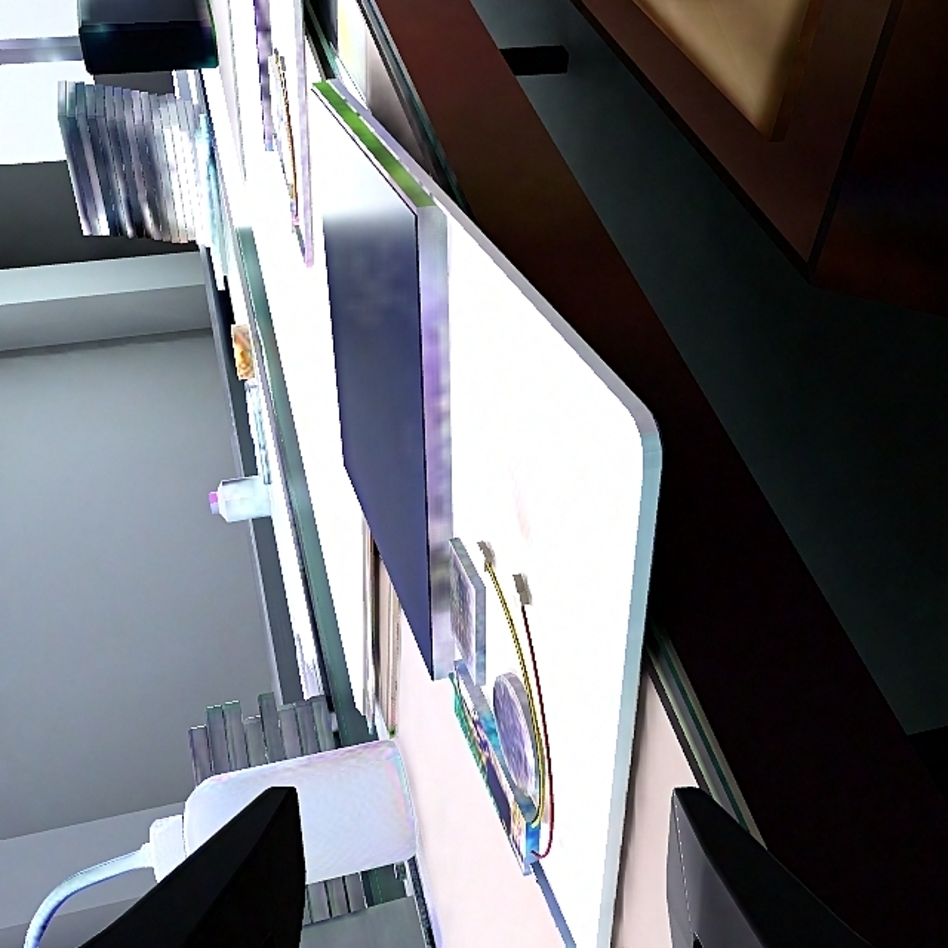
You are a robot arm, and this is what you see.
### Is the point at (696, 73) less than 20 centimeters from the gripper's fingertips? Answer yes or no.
no

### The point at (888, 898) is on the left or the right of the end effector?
My answer: right.

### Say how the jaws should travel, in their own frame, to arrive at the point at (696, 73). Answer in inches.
You'd move 2.6 inches to the right, 2.5 inches up and 11.2 inches forward.

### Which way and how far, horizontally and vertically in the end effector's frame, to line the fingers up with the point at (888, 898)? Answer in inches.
The alignment correction needed for the point at (888, 898) in the gripper frame is 2.3 inches to the right and 1.4 inches down.

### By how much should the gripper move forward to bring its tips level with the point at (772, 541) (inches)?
Something like 3.5 inches.

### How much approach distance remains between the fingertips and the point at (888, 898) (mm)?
Approx. 28 millimeters.

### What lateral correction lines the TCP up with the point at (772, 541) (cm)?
Best guess: 5.3 centimeters to the right.

